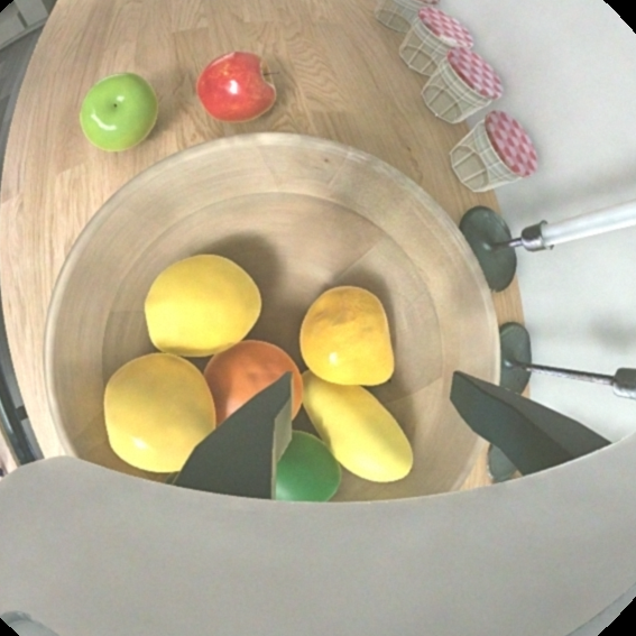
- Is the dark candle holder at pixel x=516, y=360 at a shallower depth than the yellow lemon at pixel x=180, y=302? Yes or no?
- no
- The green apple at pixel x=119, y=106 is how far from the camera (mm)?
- It's 173 millimeters away.
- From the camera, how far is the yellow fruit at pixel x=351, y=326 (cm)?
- About 19.4 centimeters.
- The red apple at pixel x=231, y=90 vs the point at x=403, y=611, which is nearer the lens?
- Pretty sure it's the point at x=403, y=611.
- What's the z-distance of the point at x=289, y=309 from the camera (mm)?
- 254 millimeters from the camera.
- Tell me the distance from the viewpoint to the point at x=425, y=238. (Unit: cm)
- The depth is 20.6 centimeters.
